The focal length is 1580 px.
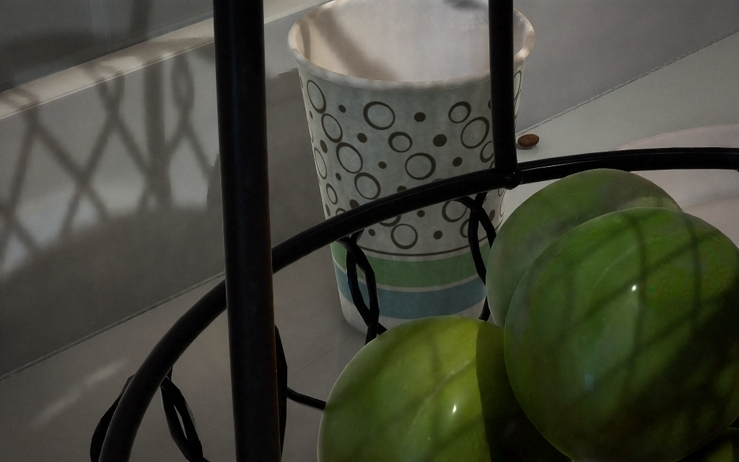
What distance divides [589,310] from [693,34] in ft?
1.51

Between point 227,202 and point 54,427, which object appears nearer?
point 227,202

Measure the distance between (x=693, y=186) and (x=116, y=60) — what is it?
0.850 feet

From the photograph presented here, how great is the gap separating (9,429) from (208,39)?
0.16 metres

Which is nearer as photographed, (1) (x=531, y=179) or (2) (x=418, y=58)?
(1) (x=531, y=179)

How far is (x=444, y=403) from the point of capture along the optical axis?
42.7 centimetres

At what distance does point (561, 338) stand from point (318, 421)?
177mm

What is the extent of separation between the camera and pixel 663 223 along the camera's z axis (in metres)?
0.41

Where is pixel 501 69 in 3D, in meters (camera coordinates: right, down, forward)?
(0.039, -0.048, 0.471)

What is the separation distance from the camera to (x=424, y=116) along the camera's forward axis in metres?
0.54

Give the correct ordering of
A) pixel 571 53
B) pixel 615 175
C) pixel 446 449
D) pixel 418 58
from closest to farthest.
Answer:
pixel 446 449
pixel 615 175
pixel 418 58
pixel 571 53

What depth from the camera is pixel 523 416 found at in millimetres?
443

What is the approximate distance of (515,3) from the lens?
71.8cm

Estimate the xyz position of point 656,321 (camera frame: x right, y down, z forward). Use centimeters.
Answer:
(7.2, 2.3, 39.7)

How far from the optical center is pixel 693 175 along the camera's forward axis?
68.9cm

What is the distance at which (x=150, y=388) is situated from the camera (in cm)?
39.9

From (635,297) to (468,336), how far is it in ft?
0.20

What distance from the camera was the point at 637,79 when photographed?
802mm

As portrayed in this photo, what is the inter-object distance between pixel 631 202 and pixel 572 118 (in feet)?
1.02

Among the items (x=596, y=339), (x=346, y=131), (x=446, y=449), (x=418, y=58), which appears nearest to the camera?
(x=596, y=339)

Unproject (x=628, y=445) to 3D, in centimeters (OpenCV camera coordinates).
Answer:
(6.6, 5.5, 40.1)

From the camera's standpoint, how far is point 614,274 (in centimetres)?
39.9

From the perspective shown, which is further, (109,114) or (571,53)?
(571,53)
